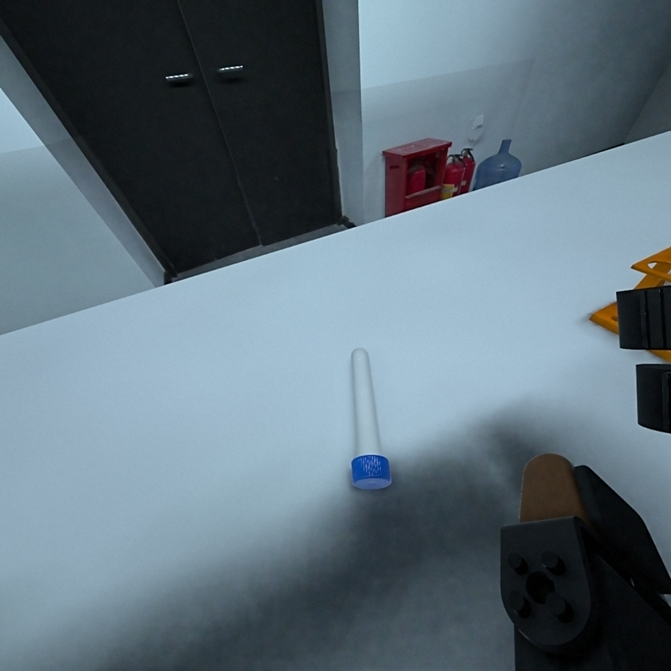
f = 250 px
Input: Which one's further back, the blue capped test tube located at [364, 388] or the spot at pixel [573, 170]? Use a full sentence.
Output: Of the blue capped test tube located at [364, 388] and the spot at pixel [573, 170], the camera is farther from the spot at pixel [573, 170].
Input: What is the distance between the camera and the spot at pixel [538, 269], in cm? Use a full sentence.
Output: The camera sees the spot at pixel [538, 269] at a depth of 26.8 centimeters.
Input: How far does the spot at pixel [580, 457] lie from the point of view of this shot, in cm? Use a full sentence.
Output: From where the picture was taken, the spot at pixel [580, 457] is about 14.3 centimeters away.
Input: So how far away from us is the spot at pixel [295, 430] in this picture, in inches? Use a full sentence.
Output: Measured from the camera, the spot at pixel [295, 430] is 6.8 inches away.
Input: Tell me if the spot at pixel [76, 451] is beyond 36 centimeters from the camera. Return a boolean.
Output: False
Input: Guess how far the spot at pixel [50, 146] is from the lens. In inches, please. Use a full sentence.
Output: In camera coordinates, the spot at pixel [50, 146] has a depth of 41.4 inches.
